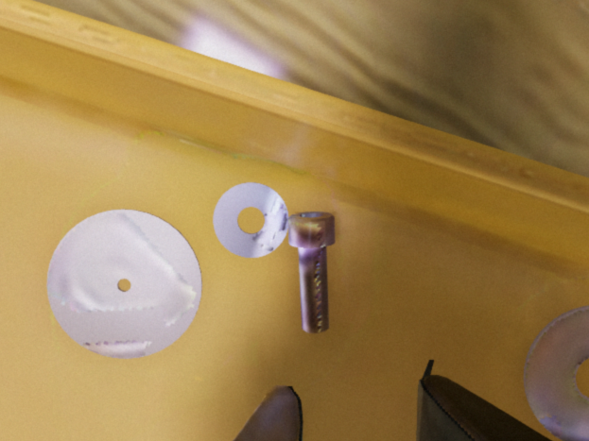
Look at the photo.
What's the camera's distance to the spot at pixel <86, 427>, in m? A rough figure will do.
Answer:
approx. 0.16 m
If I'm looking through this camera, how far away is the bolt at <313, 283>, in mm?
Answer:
approx. 147 mm
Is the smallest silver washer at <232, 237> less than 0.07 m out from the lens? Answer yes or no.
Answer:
no
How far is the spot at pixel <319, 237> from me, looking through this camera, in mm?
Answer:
approx. 144 mm
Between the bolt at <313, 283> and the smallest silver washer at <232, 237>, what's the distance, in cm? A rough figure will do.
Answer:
approx. 2 cm
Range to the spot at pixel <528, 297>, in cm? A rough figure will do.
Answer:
approx. 16 cm
